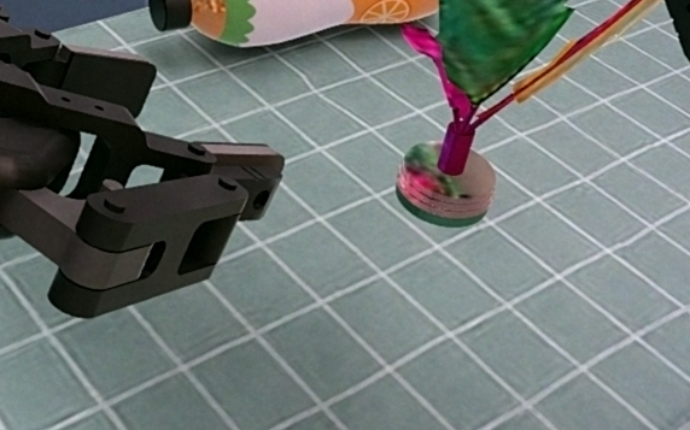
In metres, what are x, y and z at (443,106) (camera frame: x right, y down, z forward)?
(0.059, -0.065, 0.645)

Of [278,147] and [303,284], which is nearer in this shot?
[303,284]

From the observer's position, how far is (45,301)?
46.8 cm

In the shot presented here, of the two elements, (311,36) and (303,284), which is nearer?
(303,284)

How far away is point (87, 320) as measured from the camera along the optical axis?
464 millimetres

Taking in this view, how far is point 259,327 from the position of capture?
18.84 inches

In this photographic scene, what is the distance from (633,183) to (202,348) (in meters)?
0.279

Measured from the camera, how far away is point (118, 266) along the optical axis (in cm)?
22.2

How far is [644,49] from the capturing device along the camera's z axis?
0.739m

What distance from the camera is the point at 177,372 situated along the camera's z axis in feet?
1.476

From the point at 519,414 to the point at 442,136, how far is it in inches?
8.00

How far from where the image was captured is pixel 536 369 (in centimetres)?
48.7

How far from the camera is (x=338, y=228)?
54.1 cm

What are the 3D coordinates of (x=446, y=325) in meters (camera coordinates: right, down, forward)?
(0.046, 0.051, 0.499)

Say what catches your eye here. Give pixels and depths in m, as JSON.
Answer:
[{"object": "colourful toy", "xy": [471, 39], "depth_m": 0.322}]

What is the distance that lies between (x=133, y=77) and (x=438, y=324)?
21.9 cm

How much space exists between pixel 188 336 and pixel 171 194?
0.235 metres

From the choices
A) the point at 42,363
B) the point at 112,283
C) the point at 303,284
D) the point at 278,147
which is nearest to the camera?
the point at 112,283
